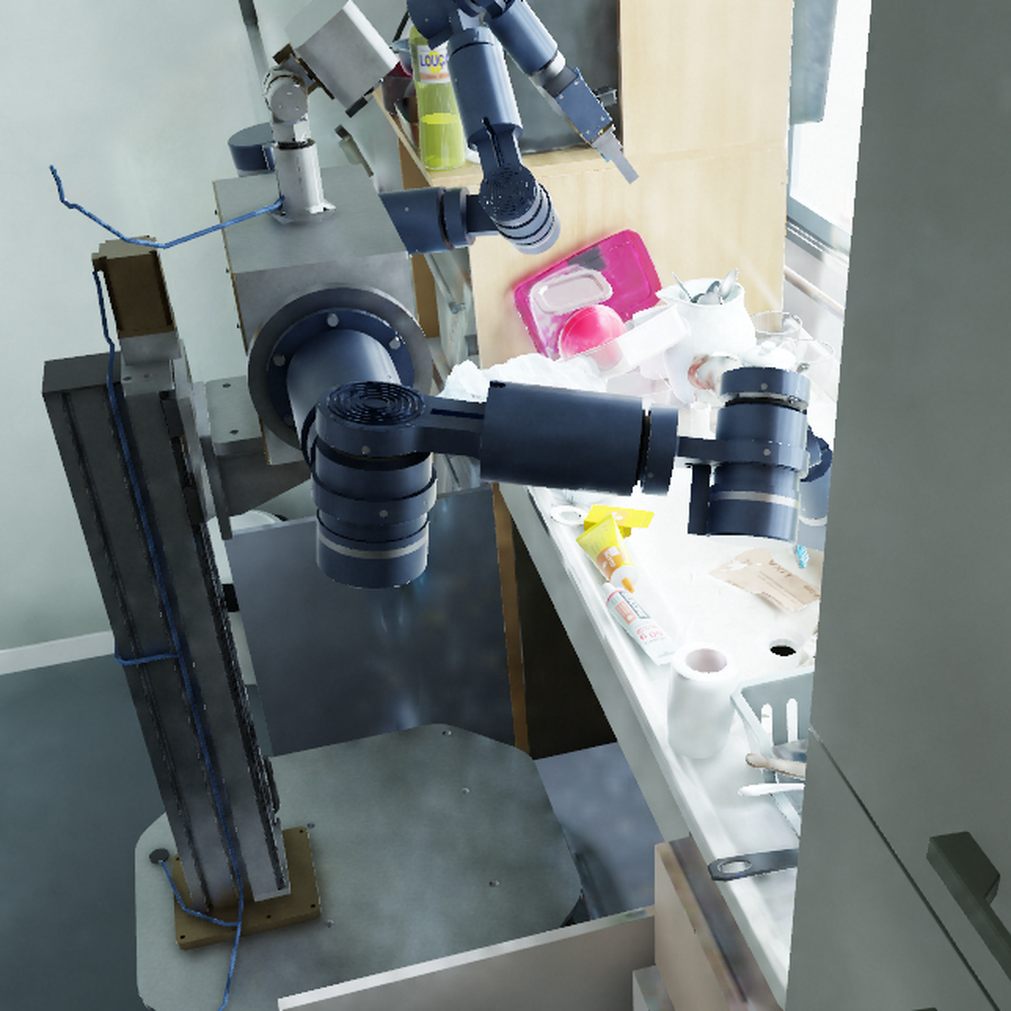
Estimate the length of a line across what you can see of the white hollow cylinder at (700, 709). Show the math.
Physical span ≈ 11.8 cm
Edge pixels: (695, 758), (708, 642)
Apparent span = sqrt((708 - 695)^2 + (758 - 642)^2) = 117 px
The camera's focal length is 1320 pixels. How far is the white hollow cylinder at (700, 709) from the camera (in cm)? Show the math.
Distance from the camera = focal length * physical span / apparent span = 1320 * 11.8 / 117 = 133.1 cm
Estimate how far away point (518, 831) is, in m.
1.915
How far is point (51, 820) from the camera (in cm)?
253.5
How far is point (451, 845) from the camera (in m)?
1.895
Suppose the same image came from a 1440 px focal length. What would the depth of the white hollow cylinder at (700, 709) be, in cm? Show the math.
Distance from the camera = focal length * physical span / apparent span = 1440 * 11.8 / 117 = 145.2 cm
